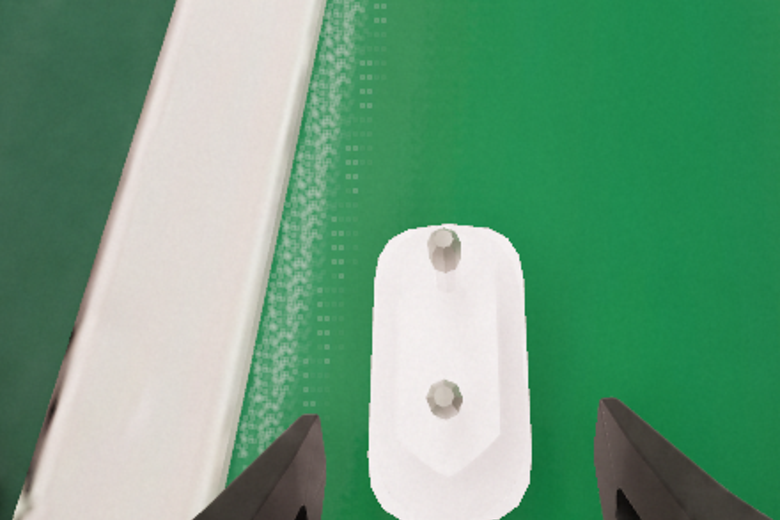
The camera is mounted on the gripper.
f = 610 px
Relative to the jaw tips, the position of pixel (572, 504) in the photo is lower.
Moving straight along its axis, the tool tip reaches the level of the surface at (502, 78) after 9.6 centimeters.
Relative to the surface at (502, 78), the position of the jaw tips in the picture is lower.
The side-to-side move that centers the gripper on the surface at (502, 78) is 1.4 centimeters to the right.
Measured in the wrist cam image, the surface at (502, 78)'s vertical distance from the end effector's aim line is 4.1 centimeters up.
